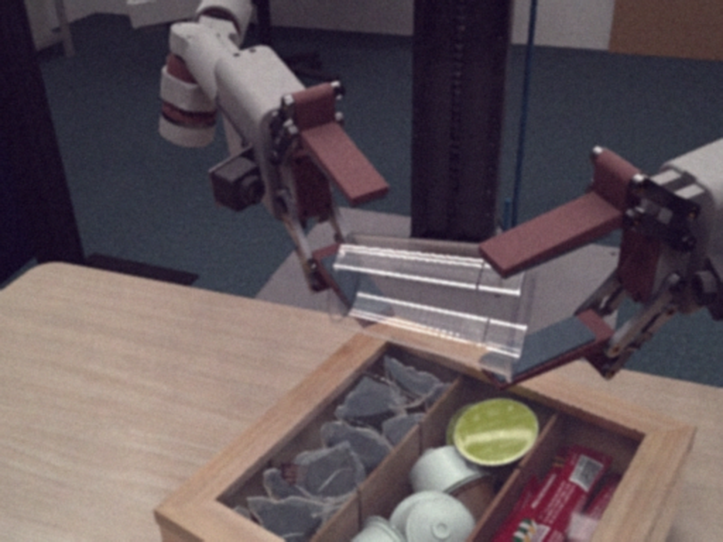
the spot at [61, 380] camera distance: 665 mm.
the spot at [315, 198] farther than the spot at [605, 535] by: 70 mm.
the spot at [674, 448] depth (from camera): 464 mm.
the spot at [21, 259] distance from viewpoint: 2130 mm.
